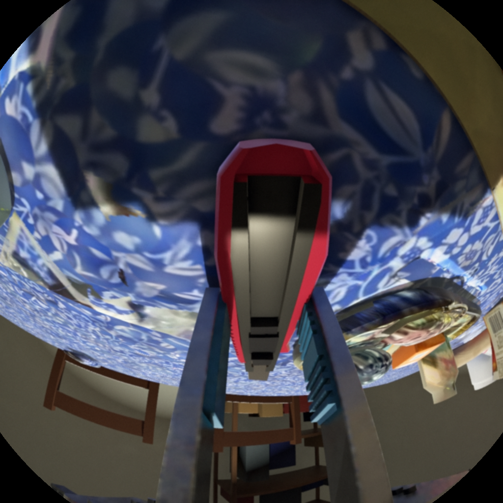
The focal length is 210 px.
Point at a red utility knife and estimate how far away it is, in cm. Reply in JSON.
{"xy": [265, 220], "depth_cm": 5.5}
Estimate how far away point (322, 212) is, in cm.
4.8
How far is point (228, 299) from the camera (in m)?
0.073
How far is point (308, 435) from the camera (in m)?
1.141
